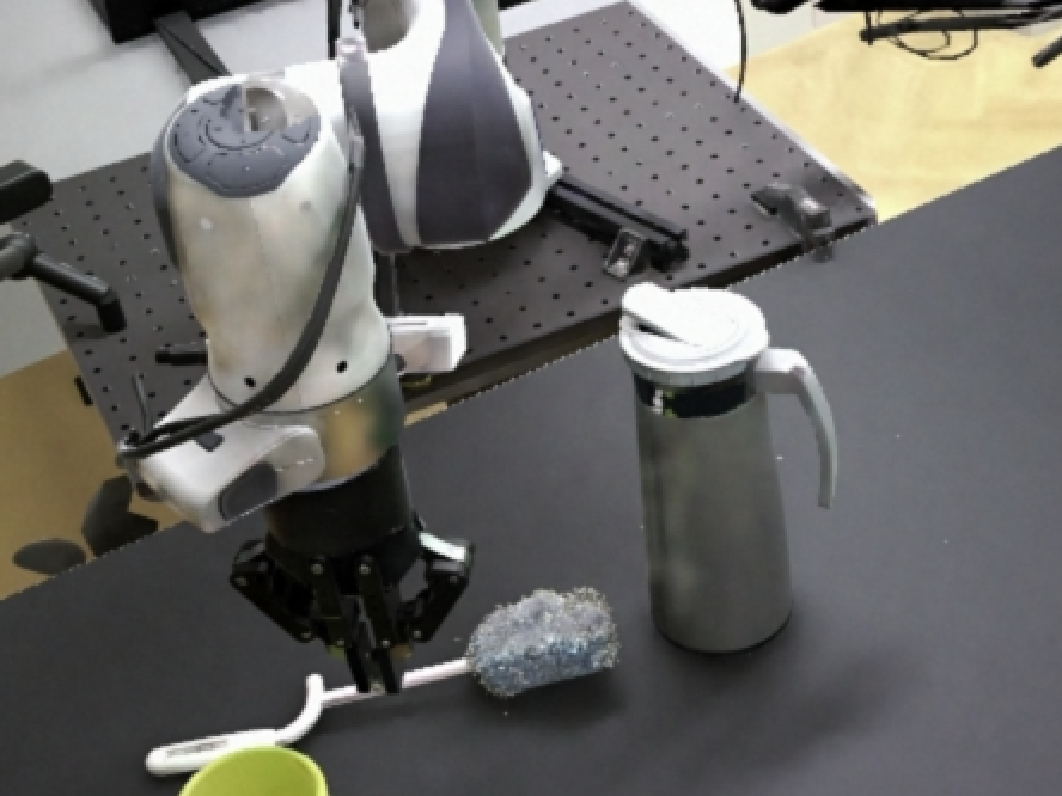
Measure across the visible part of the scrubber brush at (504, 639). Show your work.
Actual span: about 5.6 cm
Opposite edges: (495, 609), (520, 692)
Span in pixels = sqrt((520 - 495)^2 + (692 - 609)^2) = 87 px
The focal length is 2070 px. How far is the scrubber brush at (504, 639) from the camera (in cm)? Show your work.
Distance from the camera = focal length * actual span / span in pixels = 2070 * 5.6 / 87 = 133.2 cm
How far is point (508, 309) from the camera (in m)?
1.693
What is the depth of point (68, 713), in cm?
138.1
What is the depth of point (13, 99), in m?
2.120
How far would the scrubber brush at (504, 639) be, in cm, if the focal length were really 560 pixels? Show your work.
Distance from the camera = focal length * actual span / span in pixels = 560 * 5.6 / 87 = 36.0 cm
